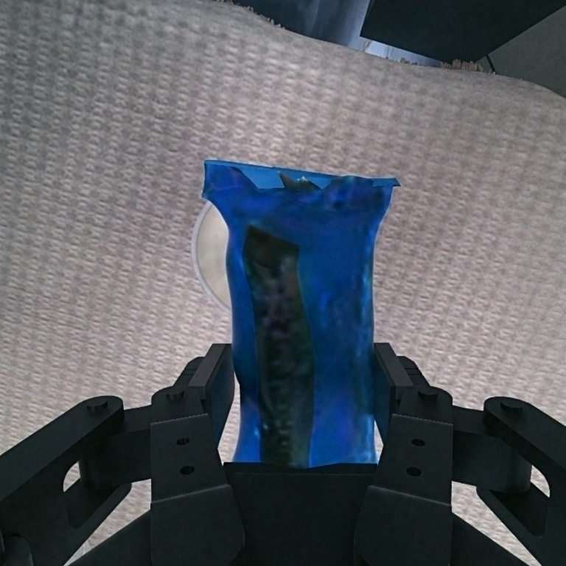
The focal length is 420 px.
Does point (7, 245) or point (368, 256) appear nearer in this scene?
point (368, 256)

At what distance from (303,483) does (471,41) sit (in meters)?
0.511

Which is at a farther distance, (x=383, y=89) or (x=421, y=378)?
(x=383, y=89)

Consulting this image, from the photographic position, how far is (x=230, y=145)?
24.7cm

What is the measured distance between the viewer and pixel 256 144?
0.246 metres

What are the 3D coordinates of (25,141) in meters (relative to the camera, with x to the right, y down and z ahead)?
(-0.153, -0.084, 0.250)

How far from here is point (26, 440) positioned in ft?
0.300

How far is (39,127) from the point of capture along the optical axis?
0.814ft

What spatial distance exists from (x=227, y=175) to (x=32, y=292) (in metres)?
0.212

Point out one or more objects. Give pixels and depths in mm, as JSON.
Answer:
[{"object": "blue packet", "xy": [282, 304], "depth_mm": 119}]

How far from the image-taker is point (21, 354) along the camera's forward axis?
28.6cm

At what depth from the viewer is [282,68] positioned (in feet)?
0.773

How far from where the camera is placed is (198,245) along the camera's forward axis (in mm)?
183

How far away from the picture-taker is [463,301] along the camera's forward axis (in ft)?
0.872

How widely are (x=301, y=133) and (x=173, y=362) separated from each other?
0.168 metres

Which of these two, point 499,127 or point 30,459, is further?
point 499,127

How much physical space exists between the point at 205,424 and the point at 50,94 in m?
0.239

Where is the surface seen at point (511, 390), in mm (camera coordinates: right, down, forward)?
(151, 71, 279)
